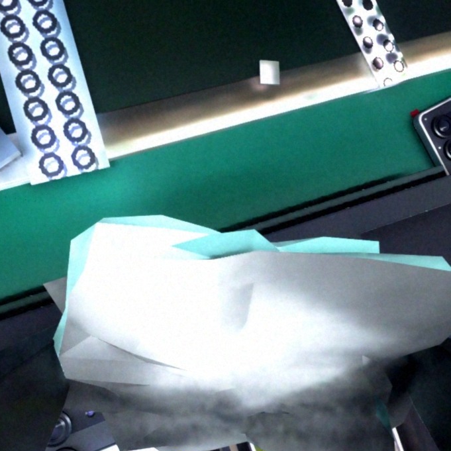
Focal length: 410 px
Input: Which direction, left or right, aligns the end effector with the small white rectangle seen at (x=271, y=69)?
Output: right
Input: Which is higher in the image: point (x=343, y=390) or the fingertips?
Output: the fingertips
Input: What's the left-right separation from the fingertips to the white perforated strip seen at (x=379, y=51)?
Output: right 11.6cm
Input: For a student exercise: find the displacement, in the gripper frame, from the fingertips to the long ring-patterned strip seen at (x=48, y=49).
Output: left 9.8cm, up 9.5cm and forward 17.5cm
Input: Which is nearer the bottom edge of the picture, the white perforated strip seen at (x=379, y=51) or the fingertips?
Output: the fingertips
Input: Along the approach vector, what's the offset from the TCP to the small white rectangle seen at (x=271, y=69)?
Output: around 19.9cm
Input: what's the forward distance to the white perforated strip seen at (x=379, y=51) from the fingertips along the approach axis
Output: around 22.0cm
